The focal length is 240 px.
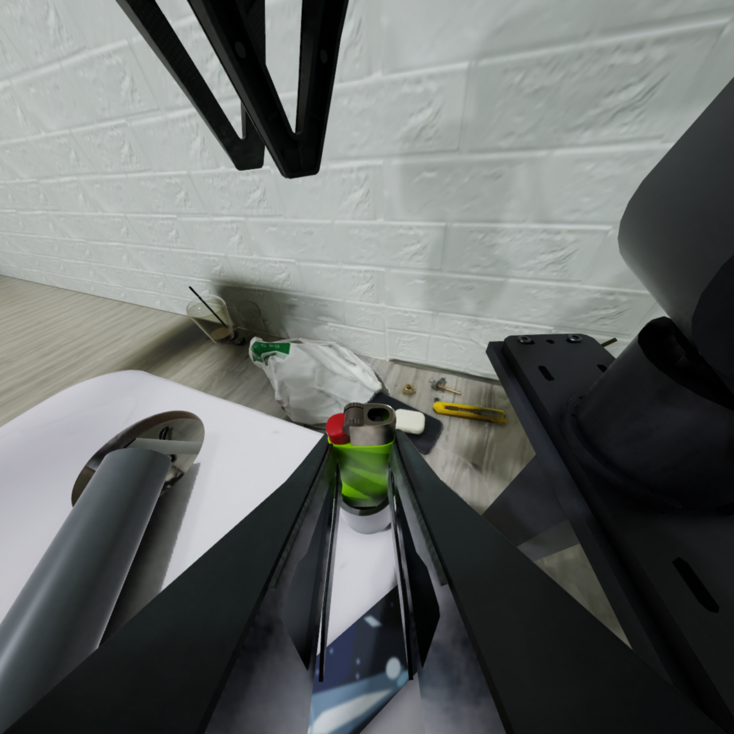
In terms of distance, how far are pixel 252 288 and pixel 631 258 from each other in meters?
0.671

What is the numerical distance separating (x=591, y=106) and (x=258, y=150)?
353 mm

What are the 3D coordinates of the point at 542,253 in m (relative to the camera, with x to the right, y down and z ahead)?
(0.253, -0.164, 0.346)

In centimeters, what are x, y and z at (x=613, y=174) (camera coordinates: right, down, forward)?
(28.1, -22.0, 27.4)

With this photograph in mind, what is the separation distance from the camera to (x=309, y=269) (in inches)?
20.00

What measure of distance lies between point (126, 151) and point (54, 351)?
2.159 ft

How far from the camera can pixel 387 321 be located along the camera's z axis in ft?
1.714

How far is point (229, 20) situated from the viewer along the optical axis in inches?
2.51

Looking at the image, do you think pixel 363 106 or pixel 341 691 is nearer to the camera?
pixel 341 691

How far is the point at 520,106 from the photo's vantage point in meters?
0.266

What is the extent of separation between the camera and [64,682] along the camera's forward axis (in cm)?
2.6

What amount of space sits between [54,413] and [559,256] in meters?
0.597

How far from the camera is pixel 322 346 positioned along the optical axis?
57.0cm

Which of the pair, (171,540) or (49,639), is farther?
(171,540)

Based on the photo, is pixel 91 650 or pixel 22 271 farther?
pixel 22 271

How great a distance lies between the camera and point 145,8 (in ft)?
0.285

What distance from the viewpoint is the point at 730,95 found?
0.069 metres
